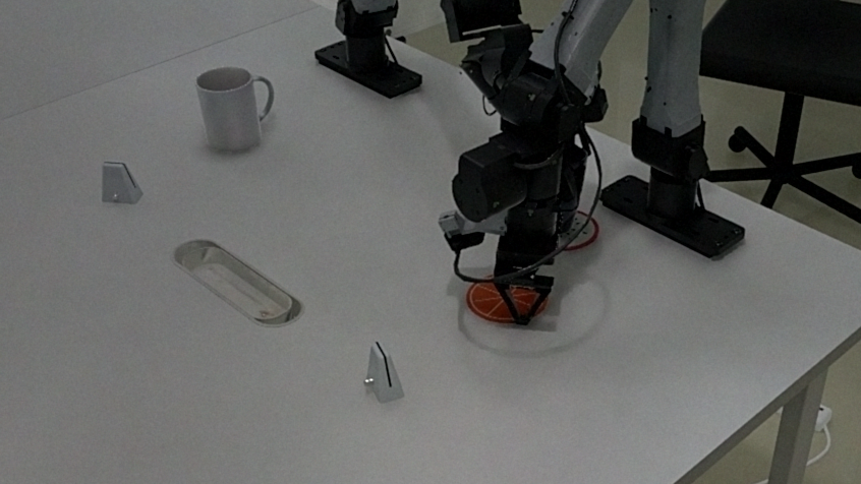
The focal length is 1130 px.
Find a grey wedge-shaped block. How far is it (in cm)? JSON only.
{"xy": [386, 370], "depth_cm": 120.4}
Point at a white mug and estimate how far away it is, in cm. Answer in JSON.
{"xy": [218, 98], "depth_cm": 157.8}
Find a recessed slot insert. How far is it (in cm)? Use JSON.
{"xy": [262, 290], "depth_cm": 141.1}
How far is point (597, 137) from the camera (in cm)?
167.3
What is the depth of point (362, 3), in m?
1.674
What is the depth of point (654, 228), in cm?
147.7
